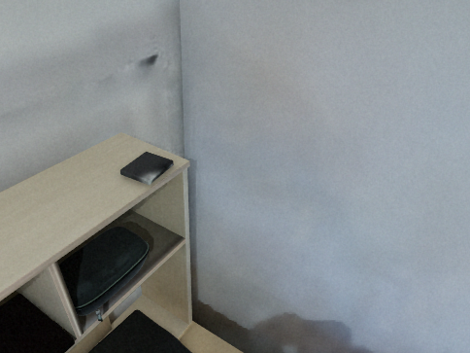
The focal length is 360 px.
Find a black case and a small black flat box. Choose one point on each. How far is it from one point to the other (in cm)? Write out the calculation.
Black case: pixel (107, 257), depth ≈ 87.4 cm
Small black flat box: pixel (150, 169), depth ≈ 86.8 cm
Difference across the image ≈ 23.9 cm
Depth difference = 87.4 - 86.8 = 0.6 cm
Distance = √(difference across the image² + depth difference²) = √(23.9² + 0.6²) = 23.9 cm
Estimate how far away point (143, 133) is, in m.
1.185
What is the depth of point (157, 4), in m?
1.035
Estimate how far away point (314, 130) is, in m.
1.084
